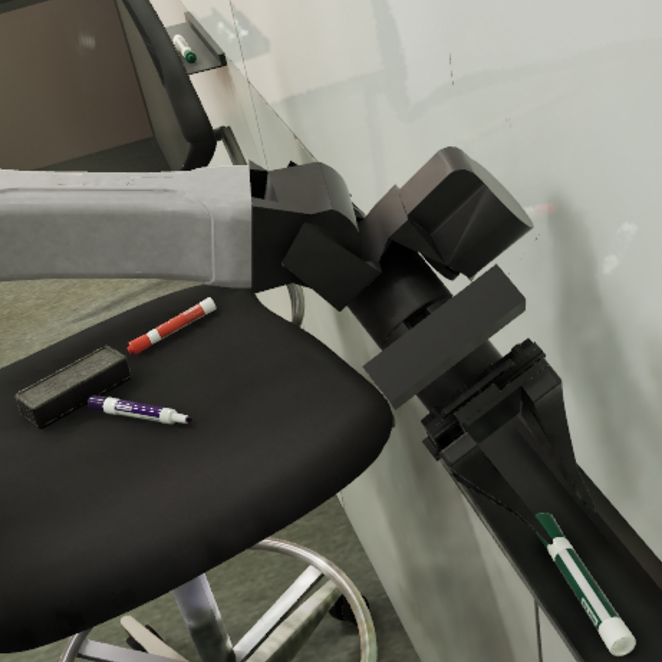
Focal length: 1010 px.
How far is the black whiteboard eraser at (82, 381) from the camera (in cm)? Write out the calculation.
Real size: about 13.2 cm
Endpoints: (22, 414), (126, 359)
Size in pixels = sqrt((126 - 22)^2 + (414 - 359)^2) = 118 px
Distance from the camera = focal length * real size / size in pixels = 1010 * 13.2 / 118 = 113.0 cm
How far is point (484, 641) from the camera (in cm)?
120.7
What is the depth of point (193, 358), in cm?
120.1
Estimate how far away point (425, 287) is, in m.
0.615
